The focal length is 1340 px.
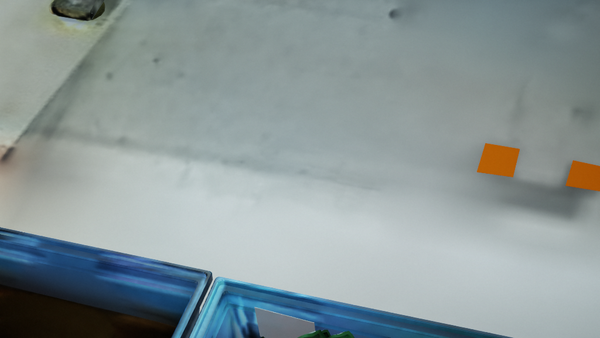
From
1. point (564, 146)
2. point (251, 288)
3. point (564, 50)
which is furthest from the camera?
point (564, 50)

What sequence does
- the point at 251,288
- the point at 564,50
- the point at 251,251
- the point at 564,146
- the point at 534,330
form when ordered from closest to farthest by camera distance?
the point at 251,288 < the point at 534,330 < the point at 251,251 < the point at 564,146 < the point at 564,50

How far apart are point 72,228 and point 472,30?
2.136 feet

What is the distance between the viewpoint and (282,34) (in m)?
1.947

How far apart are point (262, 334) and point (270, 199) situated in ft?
3.481

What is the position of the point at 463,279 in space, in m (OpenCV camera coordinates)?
(0.196, 0.131, 1.602)

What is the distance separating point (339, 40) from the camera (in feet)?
6.343

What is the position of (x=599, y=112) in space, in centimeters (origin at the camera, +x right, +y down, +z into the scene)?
(40.2, -7.6, 180.1)

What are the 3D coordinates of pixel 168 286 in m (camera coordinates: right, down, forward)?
(-0.064, 0.057, 0.653)

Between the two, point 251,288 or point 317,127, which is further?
point 317,127

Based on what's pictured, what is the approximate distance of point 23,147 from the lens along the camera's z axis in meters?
1.799

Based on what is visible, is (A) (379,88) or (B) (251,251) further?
(A) (379,88)

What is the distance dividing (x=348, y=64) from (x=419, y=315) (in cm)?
46.3

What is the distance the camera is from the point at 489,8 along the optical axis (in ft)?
6.467

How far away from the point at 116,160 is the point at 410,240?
0.411 meters

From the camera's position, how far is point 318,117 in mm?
1818

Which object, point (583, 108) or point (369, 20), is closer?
point (583, 108)

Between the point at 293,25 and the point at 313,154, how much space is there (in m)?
0.275

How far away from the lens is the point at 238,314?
2.126 ft

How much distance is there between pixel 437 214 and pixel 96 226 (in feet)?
1.406

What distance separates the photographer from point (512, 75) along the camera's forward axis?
1862 mm

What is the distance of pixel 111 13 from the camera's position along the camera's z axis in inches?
78.79

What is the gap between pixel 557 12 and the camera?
195.9 centimetres
